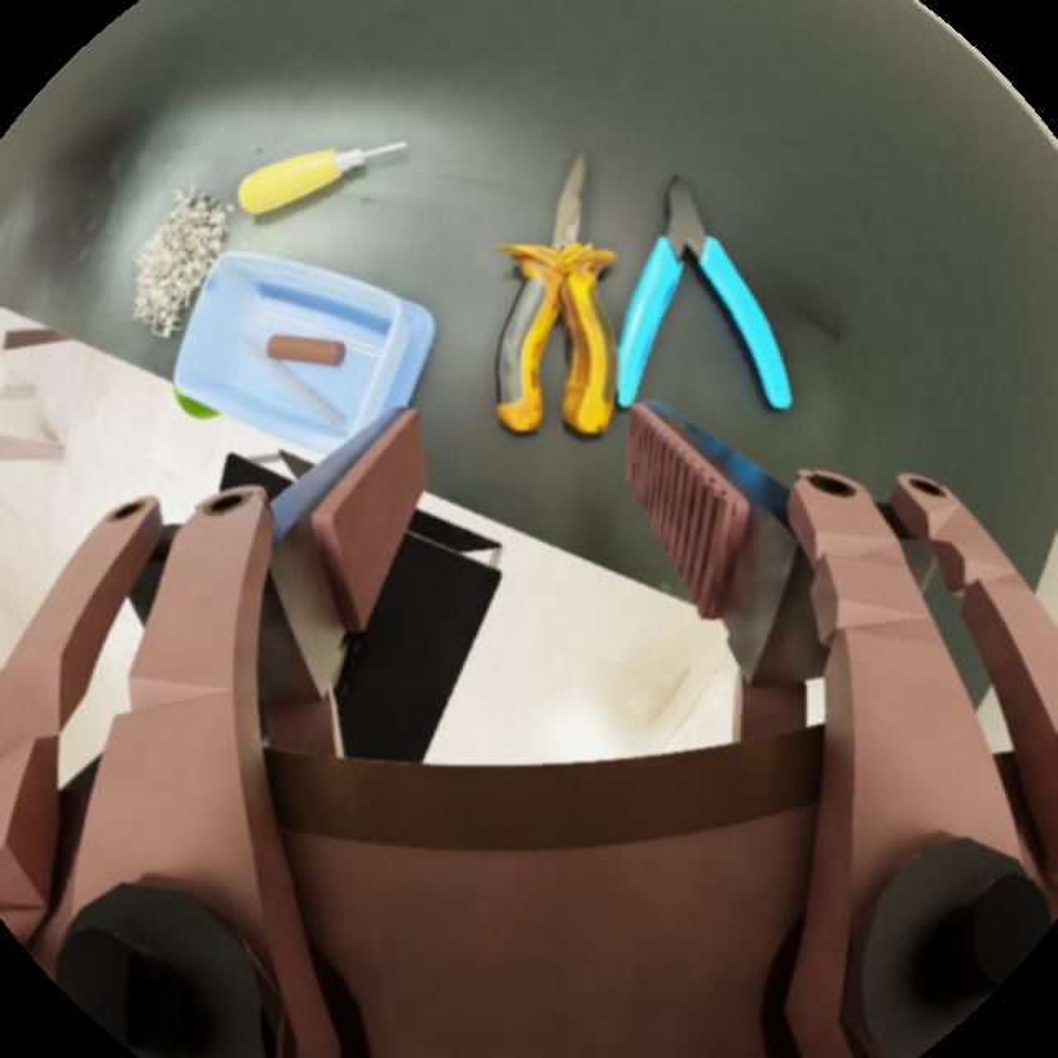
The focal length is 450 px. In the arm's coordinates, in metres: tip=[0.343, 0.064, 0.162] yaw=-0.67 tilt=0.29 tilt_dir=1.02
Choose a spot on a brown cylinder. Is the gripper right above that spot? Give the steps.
Brown cylinder: at (296, 344)
Going straight down, the gripper lands at: (530, 436)
Offset right in the image ≈ -0.110 m
Offset up in the image ≈ 0.052 m
Image right, in the arm's axes = (cos(yaw), sin(yaw)) = (cos(-0.67), sin(-0.67)) = (0.784, -0.621)
Image up, in the arm's axes = (-sin(yaw), cos(yaw)) = (0.621, 0.784)
Move = offset right · image right + offset up · image up = -0.110 · (0.784, -0.621) + 0.052 · (0.621, 0.784) = (-0.054, 0.109) m
Target = tip + move = (0.343, 0.064) + (-0.054, 0.109) = (0.289, 0.173) m
Distance to move = √((-0.054)² + 0.109²) = 0.122 m
Lined up (within 0.02 m)? 0.122 ≥ 0.02, so no
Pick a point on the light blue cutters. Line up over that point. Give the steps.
Light blue cutters: at (716, 266)
Going straight down, the gripper lands at: (530, 436)
Offset right in the image ≈ 0.091 m
Offset up in the image ≈ 0.085 m
Image right, in the arm's axes = (cos(yaw), sin(yaw)) = (cos(-0.67), sin(-0.67)) = (0.784, -0.621)
Image up, in the arm's axes = (-sin(yaw), cos(yaw)) = (0.621, 0.784)
Move = offset right · image right + offset up · image up = 0.091 · (0.784, -0.621) + 0.085 · (0.621, 0.784) = (0.124, 0.010) m
Target = tip + move = (0.343, 0.064) + (0.124, 0.010) = (0.467, 0.074) m
Distance to move = √(0.124² + 0.010²) = 0.124 m
Already lined up (within 0.02 m)? 0.124 ≥ 0.02, so no
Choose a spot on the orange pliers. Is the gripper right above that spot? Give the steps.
Orange pliers: at (590, 326)
Going straight down, the gripper lands at: (530, 436)
Offset right in the image ≈ 0.027 m
Offset up in the image ≈ 0.050 m
Image right, in the arm's axes = (cos(yaw), sin(yaw)) = (cos(-0.67), sin(-0.67)) = (0.784, -0.621)
Image up, in the arm's axes = (-sin(yaw), cos(yaw)) = (0.621, 0.784)
Move = offset right · image right + offset up · image up = 0.027 · (0.784, -0.621) + 0.050 · (0.621, 0.784) = (0.052, 0.022) m
Target = tip + move = (0.343, 0.064) + (0.052, 0.022) = (0.395, 0.086) m
Distance to move = √(0.052² + 0.022²) = 0.056 m
Lined up (within 0.02 m)? 0.056 ≥ 0.02, so no
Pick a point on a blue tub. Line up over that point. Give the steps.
Blue tub: at (260, 283)
Going straight down, the gripper lands at: (530, 436)
Offset right in the image ≈ -0.140 m
Offset up in the image ≈ 0.093 m
Image right, in the arm's axes = (cos(yaw), sin(yaw)) = (cos(-0.67), sin(-0.67)) = (0.784, -0.621)
Image up, in the arm's axes = (-sin(yaw), cos(yaw)) = (0.621, 0.784)
Move = offset right · image right + offset up · image up = -0.140 · (0.784, -0.621) + 0.093 · (0.621, 0.784) = (-0.052, 0.160) m
Target = tip + move = (0.343, 0.064) + (-0.052, 0.160) = (0.291, 0.224) m
Distance to move = √((-0.052)² + 0.160²) = 0.168 m
Already lined up (within 0.02 m)? 0.168 ≥ 0.02, so no
